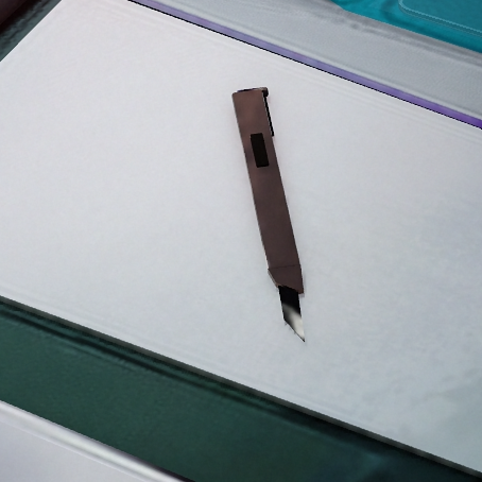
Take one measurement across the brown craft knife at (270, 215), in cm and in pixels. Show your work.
Real size ≈ 1.4 cm
Edge pixels: (257, 218), (288, 212)
Size in pixels = √((288 − 257)² + (218 − 212)²) = 32 px
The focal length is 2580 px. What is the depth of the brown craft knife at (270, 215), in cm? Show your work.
Distance from the camera = focal length × real size / size in pixels = 2580 × 1.4 / 32 = 112.9 cm
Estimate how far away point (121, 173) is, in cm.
116.7
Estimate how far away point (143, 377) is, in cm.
107.6
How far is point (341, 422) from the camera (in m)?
1.043
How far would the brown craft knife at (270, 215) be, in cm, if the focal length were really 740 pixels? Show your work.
Distance from the camera = focal length × real size / size in pixels = 740 × 1.4 / 32 = 32.4 cm
